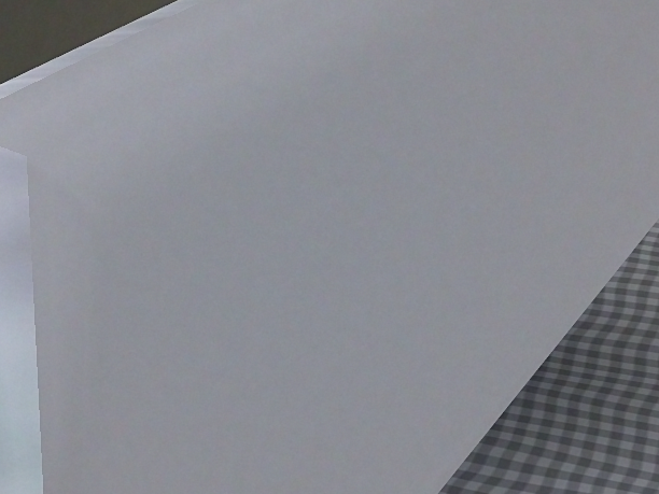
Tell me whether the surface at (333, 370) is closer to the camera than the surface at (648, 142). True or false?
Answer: True.
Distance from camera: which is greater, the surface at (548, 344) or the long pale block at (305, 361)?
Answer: surface at (548, 344)
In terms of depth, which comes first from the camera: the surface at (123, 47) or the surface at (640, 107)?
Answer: surface at (123, 47)
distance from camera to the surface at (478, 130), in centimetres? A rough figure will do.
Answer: 116
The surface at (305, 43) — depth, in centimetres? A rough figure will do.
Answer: 105
